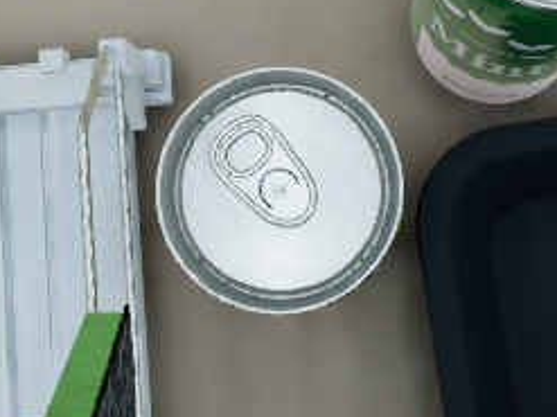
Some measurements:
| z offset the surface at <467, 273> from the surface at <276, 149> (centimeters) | 9.3 |
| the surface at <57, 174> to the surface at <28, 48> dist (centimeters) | 4.6 |
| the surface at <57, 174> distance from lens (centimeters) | 34.1 |
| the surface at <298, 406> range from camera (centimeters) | 34.4 |
